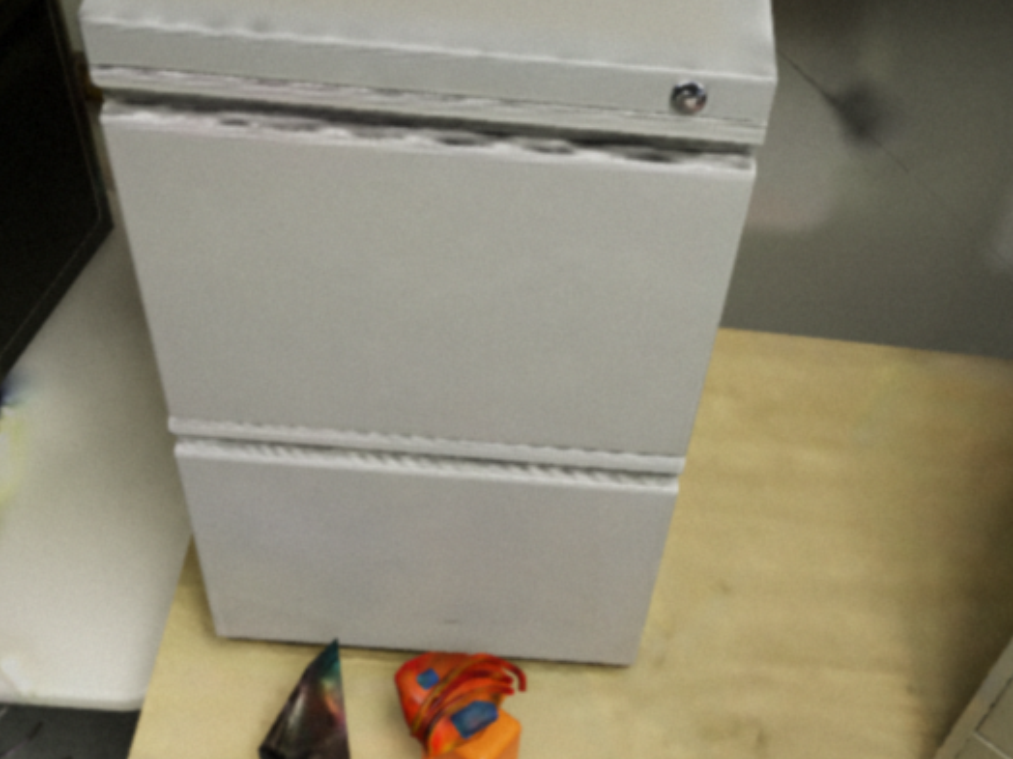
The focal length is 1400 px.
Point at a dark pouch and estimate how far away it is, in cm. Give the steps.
Position in the image: (314, 721)
Edges: (267, 735), (347, 726)
Size in the image = sqrt((347 - 267)**2 + (735 - 726)**2) = 81 px
Real size ~ 6.7 cm
Depth = focal length * real size / size in the image = 1400 * 6.7 / 81 = 115.8 cm
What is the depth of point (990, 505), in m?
1.479
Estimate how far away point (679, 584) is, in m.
1.391
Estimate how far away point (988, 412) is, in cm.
155.4
